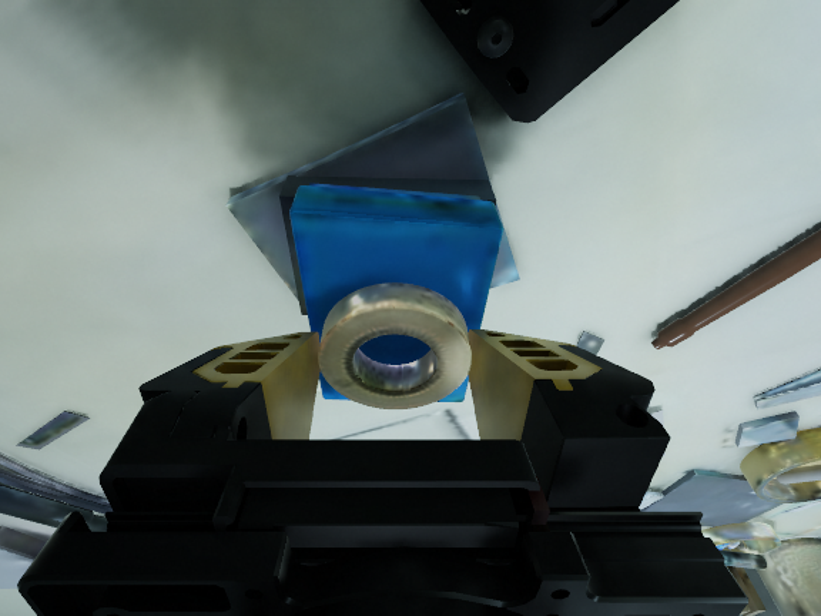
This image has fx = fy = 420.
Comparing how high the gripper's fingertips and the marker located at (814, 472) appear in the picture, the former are higher.
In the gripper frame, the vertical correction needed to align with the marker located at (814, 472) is 19.5 centimetres down.
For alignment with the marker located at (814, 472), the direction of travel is right.
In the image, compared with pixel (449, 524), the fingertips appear higher.
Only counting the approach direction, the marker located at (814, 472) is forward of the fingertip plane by 10.5 centimetres.
